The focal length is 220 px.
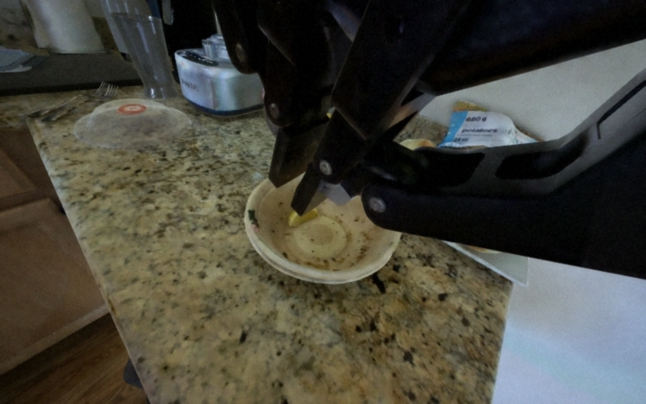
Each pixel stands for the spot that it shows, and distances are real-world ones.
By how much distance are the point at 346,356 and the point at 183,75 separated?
69.9 centimetres

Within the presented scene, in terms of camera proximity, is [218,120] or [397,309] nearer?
[397,309]

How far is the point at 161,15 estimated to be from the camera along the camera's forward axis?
0.682 meters

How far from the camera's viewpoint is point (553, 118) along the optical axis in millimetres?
412

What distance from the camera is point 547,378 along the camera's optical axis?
640mm

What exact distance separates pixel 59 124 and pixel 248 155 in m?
0.402

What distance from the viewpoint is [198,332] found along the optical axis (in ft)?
0.747

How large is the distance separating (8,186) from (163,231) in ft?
1.859

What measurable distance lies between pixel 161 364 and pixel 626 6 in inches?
12.19

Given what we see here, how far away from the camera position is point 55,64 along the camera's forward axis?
26.20 inches

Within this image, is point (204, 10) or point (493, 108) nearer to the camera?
point (493, 108)

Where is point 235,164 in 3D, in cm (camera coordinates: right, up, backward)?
(-18.1, 7.8, -45.4)

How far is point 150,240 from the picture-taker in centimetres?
29.8

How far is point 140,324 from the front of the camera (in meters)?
0.225

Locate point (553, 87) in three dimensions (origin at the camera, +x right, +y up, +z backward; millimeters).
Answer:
(417, 208, -396)

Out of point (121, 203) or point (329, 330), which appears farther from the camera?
point (121, 203)

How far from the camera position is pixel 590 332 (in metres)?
0.521

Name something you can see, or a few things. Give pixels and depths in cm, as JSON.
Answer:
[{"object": "clear container", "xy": [150, 64], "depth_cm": 58.1}, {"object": "clear plastic lid", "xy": [165, 126], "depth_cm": 49.0}]
